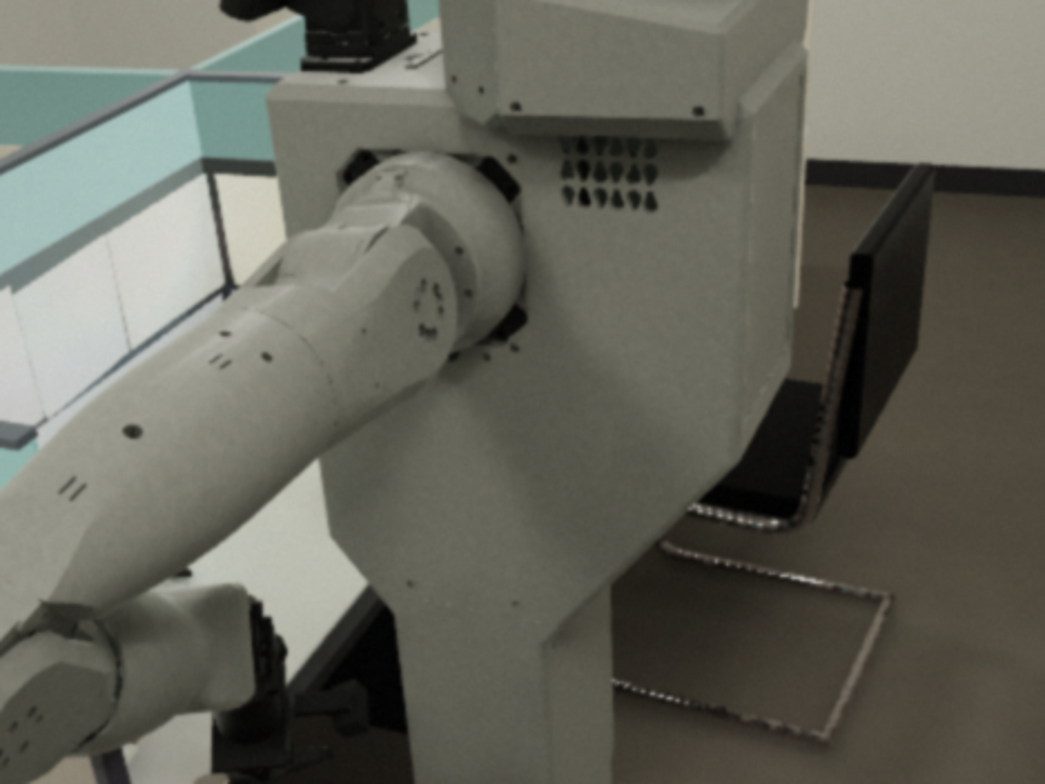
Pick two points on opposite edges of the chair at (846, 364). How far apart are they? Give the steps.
Physical size ≈ 58.8 cm
Edges: (742, 529), (928, 236)
Size in the image = √((928 - 742)² + (529 - 236)²) = 347 px
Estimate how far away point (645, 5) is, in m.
0.905
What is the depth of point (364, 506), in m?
1.269
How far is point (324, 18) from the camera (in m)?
1.105
